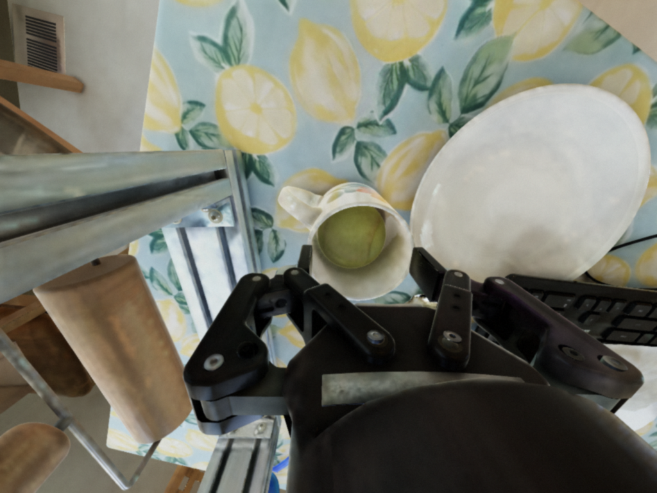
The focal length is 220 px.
Work out how far the surface at (296, 325) is from the camera's viewpoint.
=> 11.4 cm.
Quick one: depth of the wooden cylinder at (89, 308)?
=> 10.7 cm.
how far the surface at (163, 291) from the wooden cylinder at (89, 308)
=> 23.2 cm.
